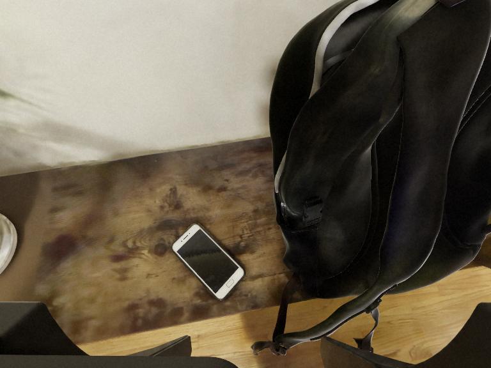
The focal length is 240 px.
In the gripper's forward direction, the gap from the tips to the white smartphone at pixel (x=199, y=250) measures 29 centimetres.
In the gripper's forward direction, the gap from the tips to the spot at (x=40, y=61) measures 27 centimetres.
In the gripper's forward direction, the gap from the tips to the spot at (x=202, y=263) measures 27 centimetres.
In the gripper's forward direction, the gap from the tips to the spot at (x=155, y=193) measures 37 centimetres.
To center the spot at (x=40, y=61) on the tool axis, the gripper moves 30 centimetres left and 19 centimetres up.
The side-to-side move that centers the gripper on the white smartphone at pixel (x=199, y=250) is 10 centimetres left.
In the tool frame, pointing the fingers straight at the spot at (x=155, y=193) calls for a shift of 21 centimetres left and 4 centimetres down.
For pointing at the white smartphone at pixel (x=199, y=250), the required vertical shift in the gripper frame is down.
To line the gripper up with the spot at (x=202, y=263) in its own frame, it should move 9 centimetres left and 14 centimetres down.
